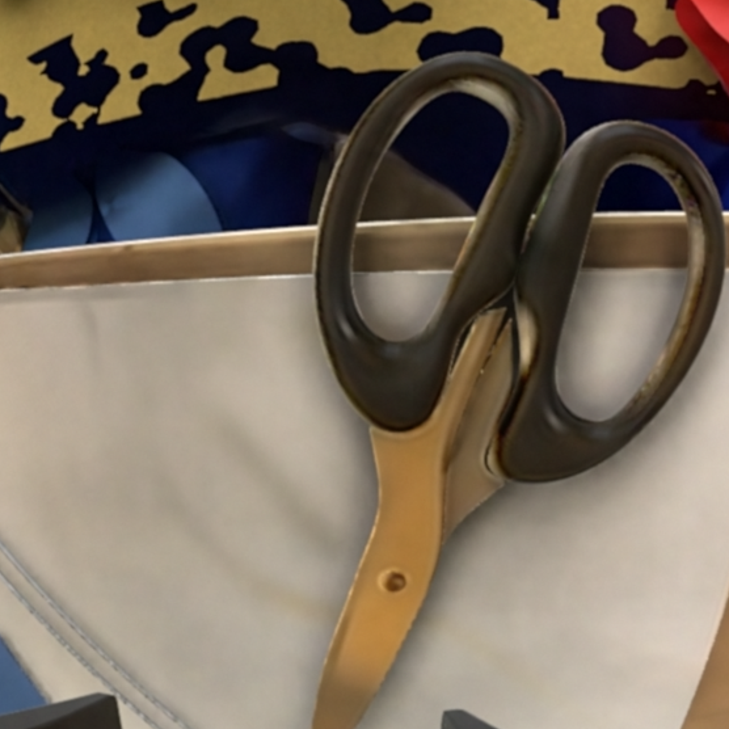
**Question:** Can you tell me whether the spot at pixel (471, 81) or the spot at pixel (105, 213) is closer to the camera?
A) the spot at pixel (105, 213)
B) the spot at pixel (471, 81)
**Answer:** B

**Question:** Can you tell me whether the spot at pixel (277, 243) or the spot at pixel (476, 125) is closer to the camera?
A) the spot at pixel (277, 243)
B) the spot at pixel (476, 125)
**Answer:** A

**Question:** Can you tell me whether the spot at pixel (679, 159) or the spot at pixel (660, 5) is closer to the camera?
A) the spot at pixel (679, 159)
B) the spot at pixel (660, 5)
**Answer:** A

